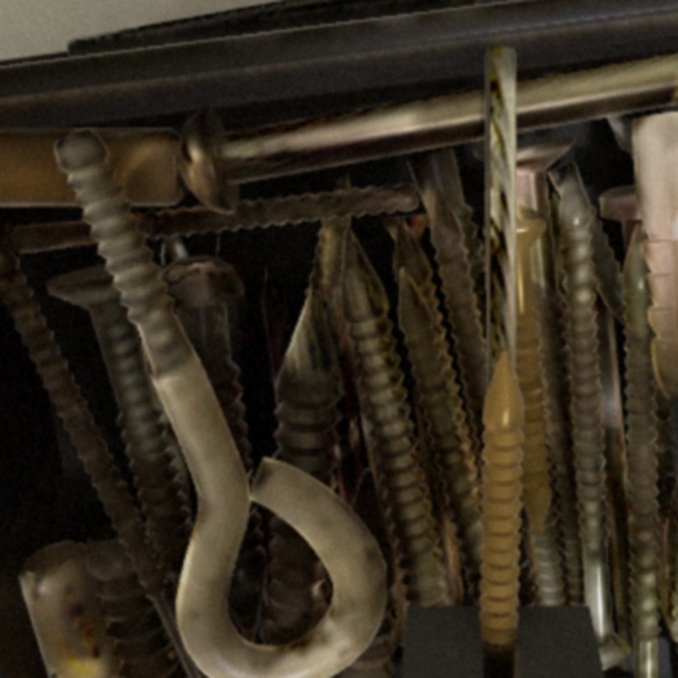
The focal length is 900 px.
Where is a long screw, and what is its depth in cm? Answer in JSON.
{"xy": [591, 457], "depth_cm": 10.0}
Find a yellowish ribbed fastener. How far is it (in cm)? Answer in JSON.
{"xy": [503, 487], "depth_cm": 7.6}
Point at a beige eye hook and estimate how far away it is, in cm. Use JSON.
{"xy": [324, 527], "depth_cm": 9.3}
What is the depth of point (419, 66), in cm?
9.4
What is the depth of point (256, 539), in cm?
10.3
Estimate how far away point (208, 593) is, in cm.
9.2
